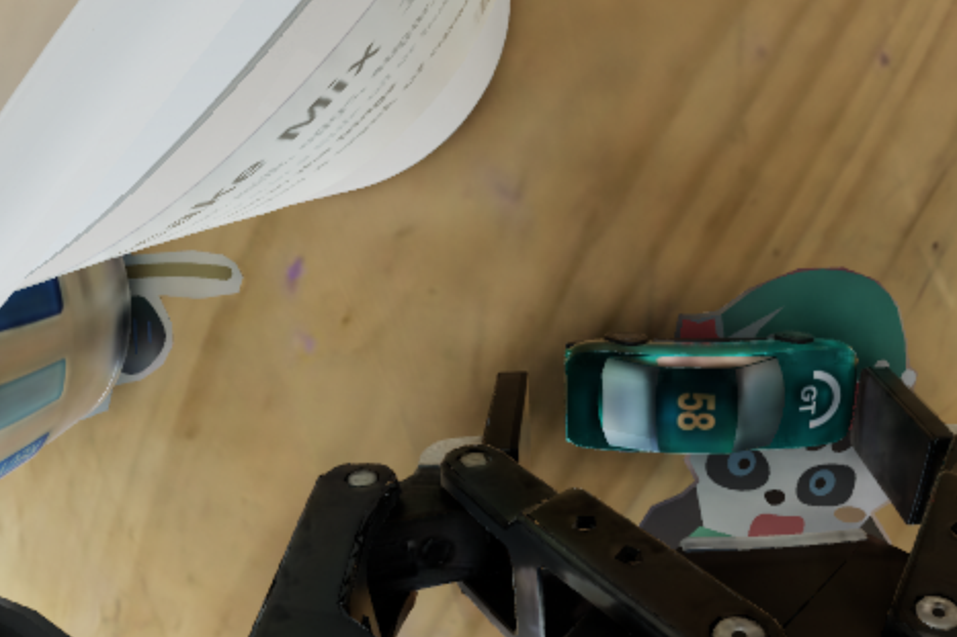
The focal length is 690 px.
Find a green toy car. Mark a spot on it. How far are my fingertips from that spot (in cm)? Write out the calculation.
Where the fingertips would meet: pixel (692, 386), depth ≈ 17.1 cm
Green toy car: pixel (644, 388), depth ≈ 14.5 cm
Ahead = object depth − fingertip depth = 14.5 − 17.1 = -2.6 cm
Right of the fingertips ≈ -1.4 cm
Down from the fingertips ≈ 0.0 cm
Straight-line distance = √(ahead² + right² + down²) = √((-2.6)² + (-1.4)² + 0.0²) = 3.0 cm
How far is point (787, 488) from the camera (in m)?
0.17
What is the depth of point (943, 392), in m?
0.17
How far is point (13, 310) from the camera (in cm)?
10.4
